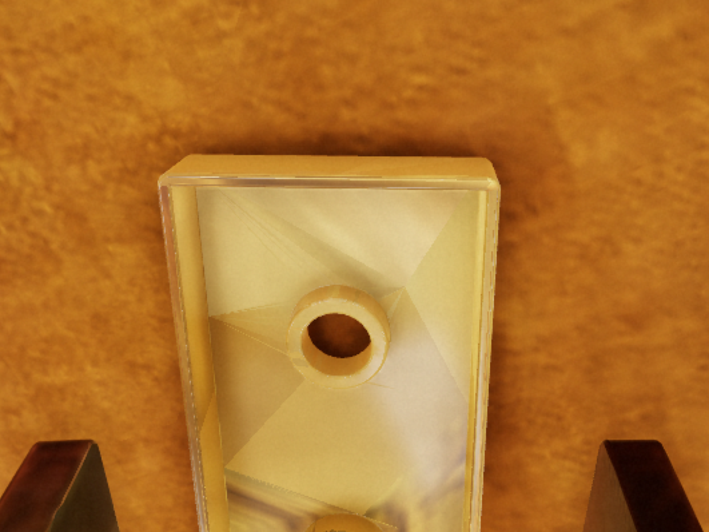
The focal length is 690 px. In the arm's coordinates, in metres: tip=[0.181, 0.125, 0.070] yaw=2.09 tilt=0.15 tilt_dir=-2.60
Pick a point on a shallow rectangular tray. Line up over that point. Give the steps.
Shallow rectangular tray: pixel (377, 413)
Spot straight below the gripper: (348, 430)
Gap right in the image ≈ 0.004 m
Gap up in the image ≈ 0.003 m
Image right, in the arm's axes = (cos(yaw), sin(yaw)) = (cos(2.09), sin(2.09)) = (-0.496, 0.868)
Image up, in the arm's axes = (-sin(yaw), cos(yaw)) = (-0.868, -0.496)
Move = gap right × image right + gap up × image up = 0.004 × (-0.496, 0.868) + 0.003 × (-0.868, -0.496) = (-0.005, 0.002) m
New position = tip + move = (0.181, 0.125) + (-0.005, 0.002) = (0.176, 0.127) m
Length of the move = √((-0.005)² + 0.002²) = 0.005 m
Lined up before moving (within 0.02 m)? 0.005 < 0.02, so yes
